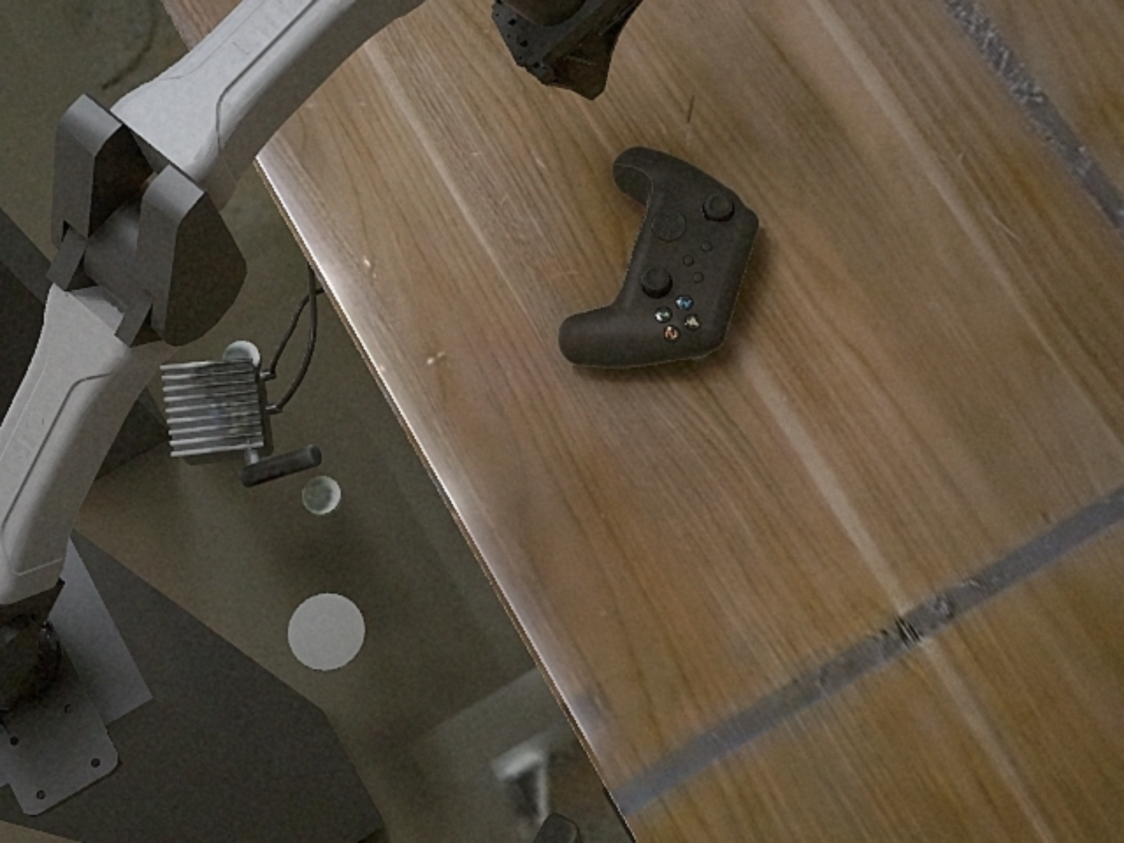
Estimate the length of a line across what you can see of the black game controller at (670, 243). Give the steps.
Actual span ≈ 14.1 cm
Endpoints: (631, 366), (696, 166)
Apparent span = √((696 - 631)² + (366 - 166)²) = 210 px
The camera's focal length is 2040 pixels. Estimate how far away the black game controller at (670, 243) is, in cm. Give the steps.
Distance from the camera = focal length · actual span / apparent span = 2040 · 14.1 / 210 = 137.0 cm
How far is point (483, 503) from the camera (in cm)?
133.4
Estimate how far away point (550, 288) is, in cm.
137.3
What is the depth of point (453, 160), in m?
1.41
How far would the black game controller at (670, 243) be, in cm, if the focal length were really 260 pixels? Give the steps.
Distance from the camera = focal length · actual span / apparent span = 260 · 14.1 / 210 = 17.5 cm
